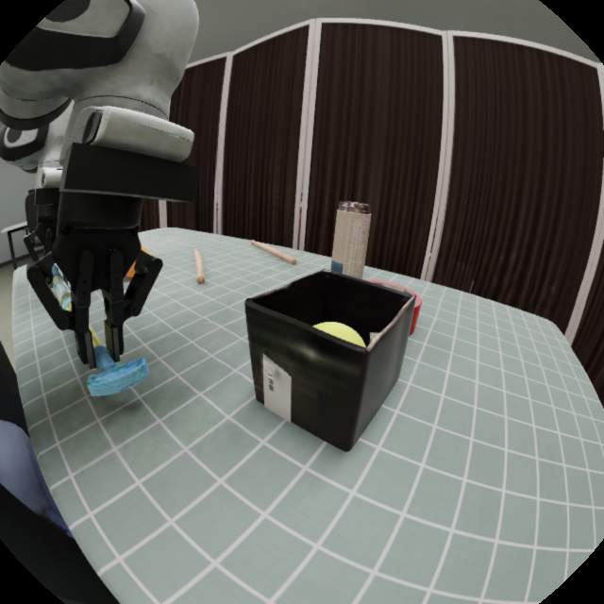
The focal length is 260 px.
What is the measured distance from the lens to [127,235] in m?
0.185

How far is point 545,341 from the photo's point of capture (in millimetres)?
343

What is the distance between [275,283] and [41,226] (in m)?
0.453

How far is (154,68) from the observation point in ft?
0.388

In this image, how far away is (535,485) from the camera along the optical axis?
0.399ft

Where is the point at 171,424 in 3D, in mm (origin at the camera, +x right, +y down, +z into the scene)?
(-109, 102, 186)

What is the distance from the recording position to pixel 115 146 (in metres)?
0.103

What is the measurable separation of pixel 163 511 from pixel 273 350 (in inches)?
5.54

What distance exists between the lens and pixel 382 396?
0.216m

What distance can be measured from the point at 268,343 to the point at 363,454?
115 mm

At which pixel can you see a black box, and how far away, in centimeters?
[331,406], 17.0 centimeters

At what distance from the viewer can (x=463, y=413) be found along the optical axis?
212 millimetres

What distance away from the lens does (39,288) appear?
0.413ft

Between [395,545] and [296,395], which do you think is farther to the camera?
[296,395]

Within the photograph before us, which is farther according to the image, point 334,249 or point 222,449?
point 334,249

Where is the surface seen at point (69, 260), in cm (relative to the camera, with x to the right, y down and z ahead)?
(-17.7, -3.1, 14.5)

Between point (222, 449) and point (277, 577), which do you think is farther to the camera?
point (222, 449)

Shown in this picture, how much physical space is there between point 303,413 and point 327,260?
501mm
